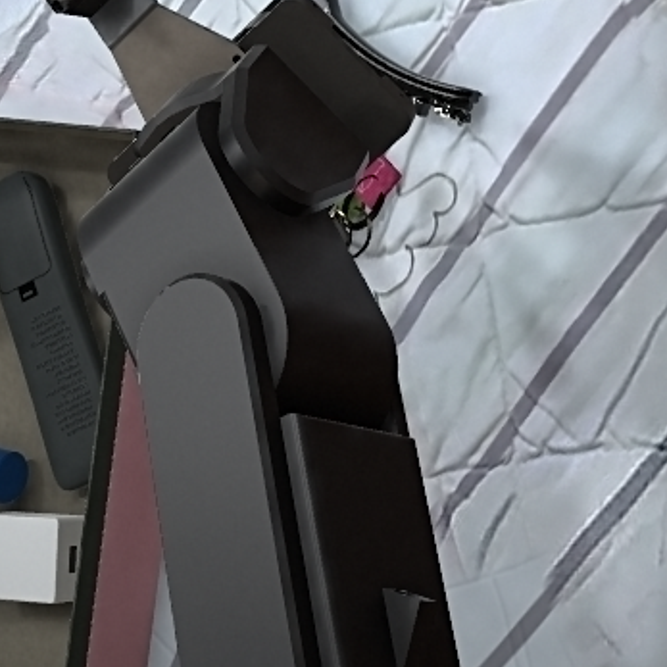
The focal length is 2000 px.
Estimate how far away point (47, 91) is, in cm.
99.6
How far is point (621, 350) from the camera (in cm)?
83.1
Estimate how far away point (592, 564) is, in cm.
82.7
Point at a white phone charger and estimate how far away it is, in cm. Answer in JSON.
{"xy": [18, 546], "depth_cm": 93.7}
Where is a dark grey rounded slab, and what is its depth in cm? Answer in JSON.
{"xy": [62, 314], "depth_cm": 95.1}
